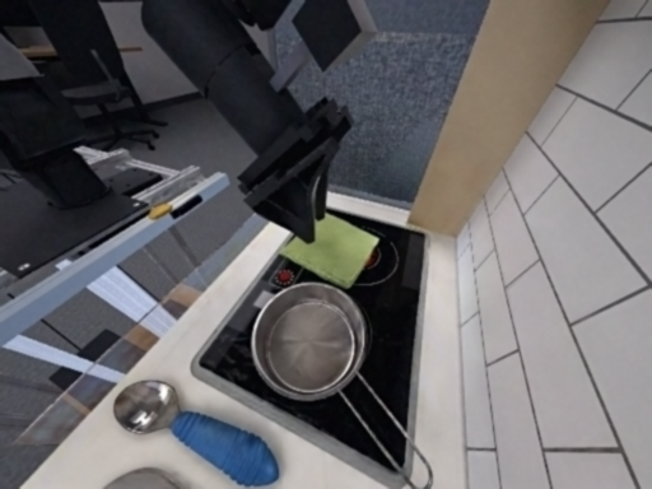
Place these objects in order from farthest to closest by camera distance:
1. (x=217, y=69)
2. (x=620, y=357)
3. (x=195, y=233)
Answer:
(x=195, y=233)
(x=217, y=69)
(x=620, y=357)

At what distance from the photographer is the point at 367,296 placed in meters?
0.233

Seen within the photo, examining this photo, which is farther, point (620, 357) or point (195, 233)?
point (195, 233)

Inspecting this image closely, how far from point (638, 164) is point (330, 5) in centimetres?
16.0

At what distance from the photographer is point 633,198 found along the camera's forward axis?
9.4 centimetres

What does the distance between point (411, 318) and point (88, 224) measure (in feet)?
1.313

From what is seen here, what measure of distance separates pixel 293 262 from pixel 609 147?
0.257 metres

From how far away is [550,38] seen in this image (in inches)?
6.44

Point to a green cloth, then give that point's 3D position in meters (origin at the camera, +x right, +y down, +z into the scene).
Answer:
[335,257], at (0.012, 0.017, 0.260)

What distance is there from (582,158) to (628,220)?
0.059 meters

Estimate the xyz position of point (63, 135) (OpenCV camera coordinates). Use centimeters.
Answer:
(-30.7, -12.7, 24.3)

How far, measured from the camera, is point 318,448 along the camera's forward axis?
0.150m

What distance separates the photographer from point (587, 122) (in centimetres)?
13.2

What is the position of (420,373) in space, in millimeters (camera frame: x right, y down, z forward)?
(84, 114, 184)

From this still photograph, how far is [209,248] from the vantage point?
3.935 feet

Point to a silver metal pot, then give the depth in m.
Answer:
(317, 354), 0.189 m

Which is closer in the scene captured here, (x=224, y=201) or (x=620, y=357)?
(x=620, y=357)

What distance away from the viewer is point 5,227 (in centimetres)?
25.4

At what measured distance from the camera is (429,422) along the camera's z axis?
6.35 inches
